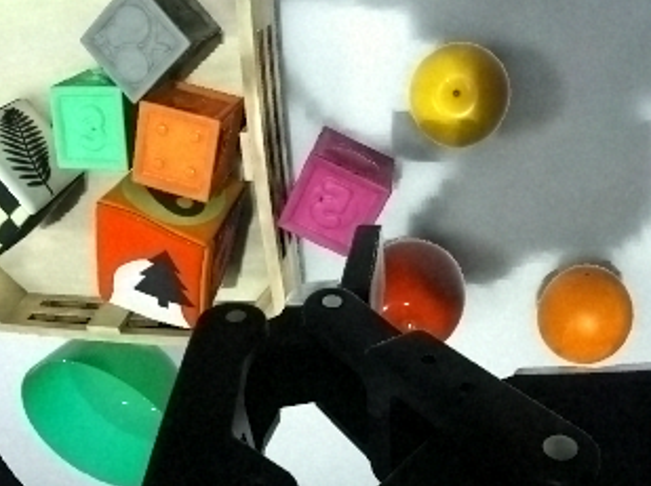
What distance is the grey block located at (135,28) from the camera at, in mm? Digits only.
311
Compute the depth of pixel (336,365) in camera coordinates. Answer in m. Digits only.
0.12
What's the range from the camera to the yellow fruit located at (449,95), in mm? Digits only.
307
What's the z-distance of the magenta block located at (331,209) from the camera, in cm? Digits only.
35
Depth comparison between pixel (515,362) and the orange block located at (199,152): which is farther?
pixel (515,362)
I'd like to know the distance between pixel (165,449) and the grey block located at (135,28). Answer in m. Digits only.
0.29
